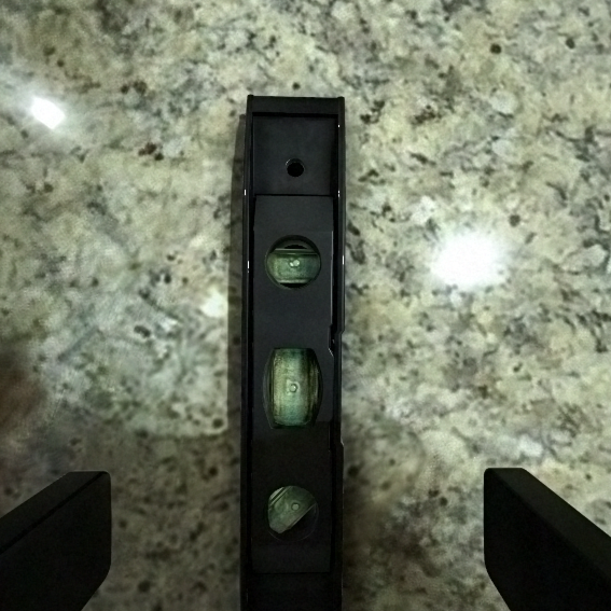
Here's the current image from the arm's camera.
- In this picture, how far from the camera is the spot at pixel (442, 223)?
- approximately 11.9 centimeters
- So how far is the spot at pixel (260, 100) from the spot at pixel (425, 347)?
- approximately 12.1 centimeters
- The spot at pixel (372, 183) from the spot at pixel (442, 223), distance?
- approximately 3.5 centimeters
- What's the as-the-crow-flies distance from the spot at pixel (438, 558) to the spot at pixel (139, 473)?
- approximately 13.4 centimeters
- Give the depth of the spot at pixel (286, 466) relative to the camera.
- approximately 10.4 centimeters
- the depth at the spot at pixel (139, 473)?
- approximately 12.1 centimeters
